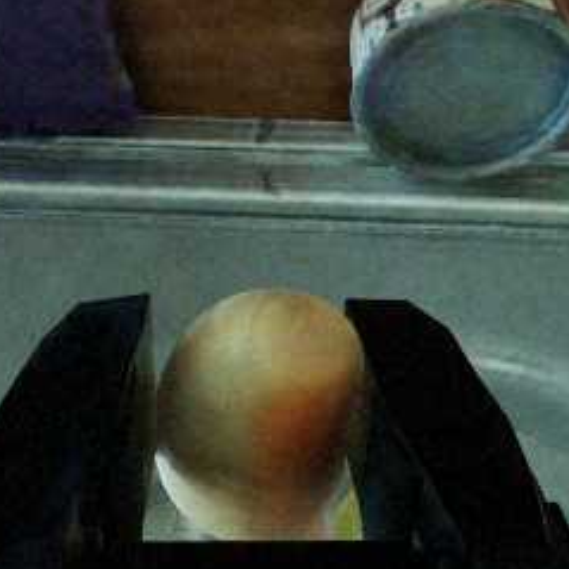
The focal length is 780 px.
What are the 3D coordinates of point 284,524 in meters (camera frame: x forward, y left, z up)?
(0.128, 0.000, -0.037)

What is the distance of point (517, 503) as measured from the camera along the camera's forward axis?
0.09 m

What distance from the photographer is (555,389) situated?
0.732 ft

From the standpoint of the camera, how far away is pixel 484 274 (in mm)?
241

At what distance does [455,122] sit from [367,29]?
42 millimetres

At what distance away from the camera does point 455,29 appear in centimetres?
21.0

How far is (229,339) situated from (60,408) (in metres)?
0.02

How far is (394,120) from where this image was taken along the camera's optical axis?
23.7 cm

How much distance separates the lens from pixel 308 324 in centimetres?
10.6

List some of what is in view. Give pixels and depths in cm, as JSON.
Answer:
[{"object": "beige tapered cylinder", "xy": [263, 382], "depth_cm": 10.5}]

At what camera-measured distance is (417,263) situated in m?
0.24

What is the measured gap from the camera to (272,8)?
233 millimetres

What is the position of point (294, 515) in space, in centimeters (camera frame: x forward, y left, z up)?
(12.6, -0.1, -3.5)
